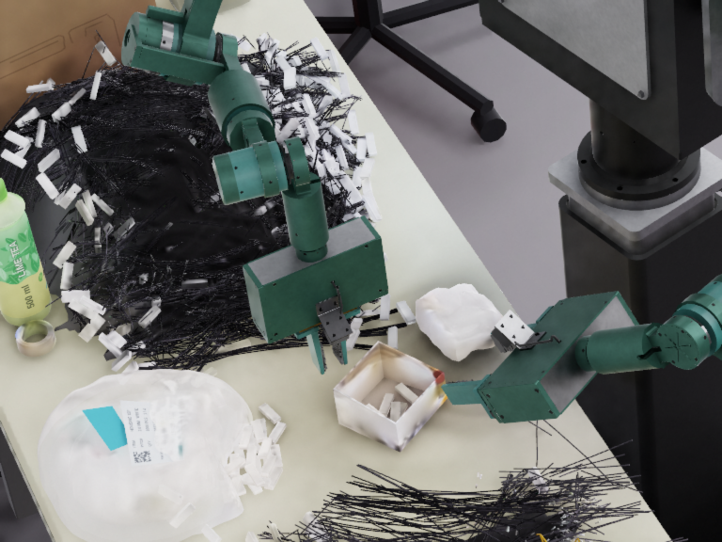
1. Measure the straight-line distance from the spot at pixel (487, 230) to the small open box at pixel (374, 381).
They're about 1.32 m apart.
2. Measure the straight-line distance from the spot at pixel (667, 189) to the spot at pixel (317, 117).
They're about 0.65 m apart.
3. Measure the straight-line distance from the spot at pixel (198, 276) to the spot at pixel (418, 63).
They're about 1.43 m apart.
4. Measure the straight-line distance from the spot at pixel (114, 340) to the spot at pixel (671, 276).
They're about 0.68 m apart.
